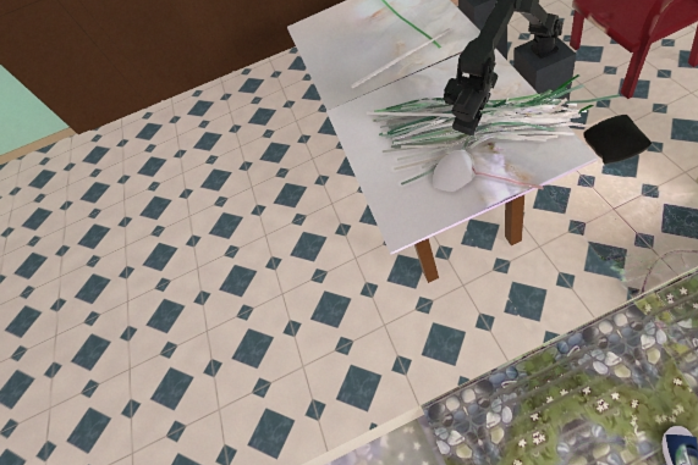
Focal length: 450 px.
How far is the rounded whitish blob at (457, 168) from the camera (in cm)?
123.5
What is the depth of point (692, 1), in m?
1.800
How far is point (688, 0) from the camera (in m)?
1.808
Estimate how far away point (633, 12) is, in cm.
183.1
